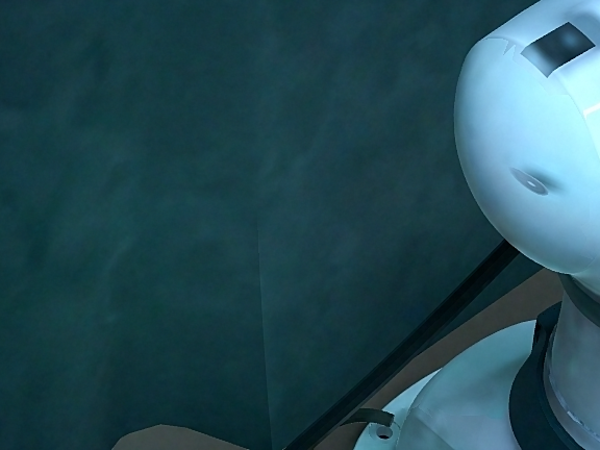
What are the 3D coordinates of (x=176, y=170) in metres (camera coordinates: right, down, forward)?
(-0.058, -0.026, 1.007)

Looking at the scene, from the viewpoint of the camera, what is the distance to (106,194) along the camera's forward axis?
98.8 cm

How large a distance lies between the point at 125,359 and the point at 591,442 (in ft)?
0.86

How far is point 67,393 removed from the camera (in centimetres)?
104.8

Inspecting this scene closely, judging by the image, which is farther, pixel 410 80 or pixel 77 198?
pixel 410 80

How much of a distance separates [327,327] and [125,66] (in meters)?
0.23

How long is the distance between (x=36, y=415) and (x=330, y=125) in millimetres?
198

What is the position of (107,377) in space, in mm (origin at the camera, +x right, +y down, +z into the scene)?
(-97, 77, 1081)

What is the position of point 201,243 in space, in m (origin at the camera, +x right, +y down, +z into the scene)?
(-0.048, 0.009, 1.042)

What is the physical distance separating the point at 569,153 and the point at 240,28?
0.777 ft

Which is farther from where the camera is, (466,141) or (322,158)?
(322,158)

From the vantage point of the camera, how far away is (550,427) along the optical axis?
3.156ft

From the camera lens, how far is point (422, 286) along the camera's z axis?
115.6 centimetres

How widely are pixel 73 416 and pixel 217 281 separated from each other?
0.10m

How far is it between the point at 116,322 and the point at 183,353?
0.176 ft

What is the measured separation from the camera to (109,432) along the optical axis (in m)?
1.12

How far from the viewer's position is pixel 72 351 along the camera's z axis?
103.3 centimetres

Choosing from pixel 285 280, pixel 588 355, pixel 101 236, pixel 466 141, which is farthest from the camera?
pixel 285 280

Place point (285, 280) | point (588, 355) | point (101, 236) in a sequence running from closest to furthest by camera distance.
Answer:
point (588, 355), point (101, 236), point (285, 280)

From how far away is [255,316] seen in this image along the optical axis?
106.9 cm

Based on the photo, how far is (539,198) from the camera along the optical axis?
0.77 meters

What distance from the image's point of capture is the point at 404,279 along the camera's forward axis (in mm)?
1141

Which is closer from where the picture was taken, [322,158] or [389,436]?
[322,158]
